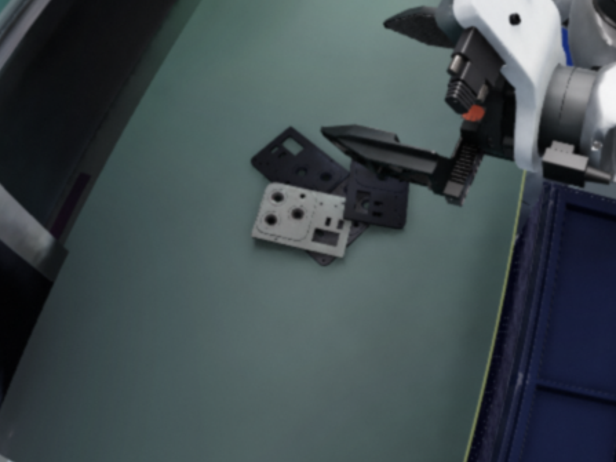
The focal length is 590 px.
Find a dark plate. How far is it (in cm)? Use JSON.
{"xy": [371, 182], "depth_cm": 47.7}
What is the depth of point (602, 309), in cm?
47.9
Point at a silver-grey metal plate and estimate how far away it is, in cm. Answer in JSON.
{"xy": [312, 217], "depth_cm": 46.3}
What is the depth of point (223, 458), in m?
0.382
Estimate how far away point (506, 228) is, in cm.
46.3
